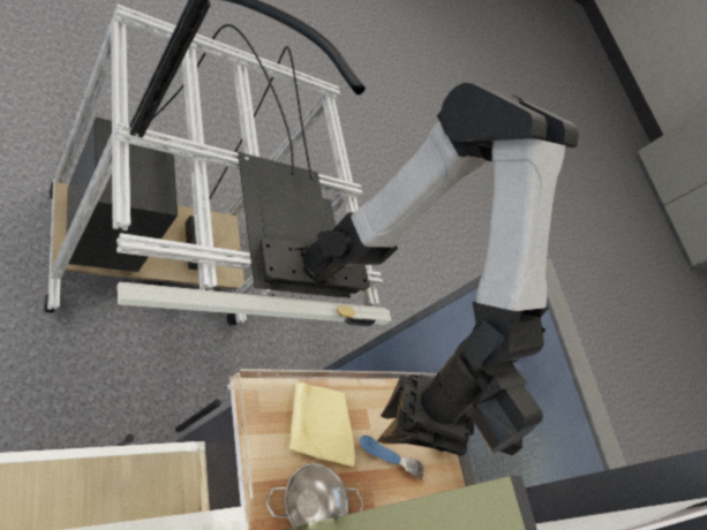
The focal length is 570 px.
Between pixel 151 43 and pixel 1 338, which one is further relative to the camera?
pixel 151 43

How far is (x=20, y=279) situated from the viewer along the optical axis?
1.24 metres

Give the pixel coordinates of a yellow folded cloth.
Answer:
[321, 436]

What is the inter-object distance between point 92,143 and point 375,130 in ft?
4.51

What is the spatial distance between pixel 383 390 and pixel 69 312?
0.79m

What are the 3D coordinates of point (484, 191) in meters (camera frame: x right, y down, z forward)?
(0.598, -0.332, 2.608)

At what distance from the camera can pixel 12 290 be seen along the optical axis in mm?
1214

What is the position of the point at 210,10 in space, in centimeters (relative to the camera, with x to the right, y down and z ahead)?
(-51.5, -91.4, 205.0)

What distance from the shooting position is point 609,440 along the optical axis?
2.624 ft

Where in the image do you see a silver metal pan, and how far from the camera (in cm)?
(307, 484), 75.1 cm

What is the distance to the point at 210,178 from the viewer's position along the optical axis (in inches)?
66.61

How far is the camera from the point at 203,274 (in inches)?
32.92

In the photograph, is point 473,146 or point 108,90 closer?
point 473,146

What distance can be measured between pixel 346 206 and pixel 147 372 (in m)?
0.63

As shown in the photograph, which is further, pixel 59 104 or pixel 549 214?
pixel 59 104

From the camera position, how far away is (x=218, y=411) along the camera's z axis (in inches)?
31.75

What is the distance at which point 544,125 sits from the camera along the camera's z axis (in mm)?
585

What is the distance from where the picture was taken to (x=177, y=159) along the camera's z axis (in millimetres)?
1650

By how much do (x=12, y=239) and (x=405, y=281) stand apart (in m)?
1.21
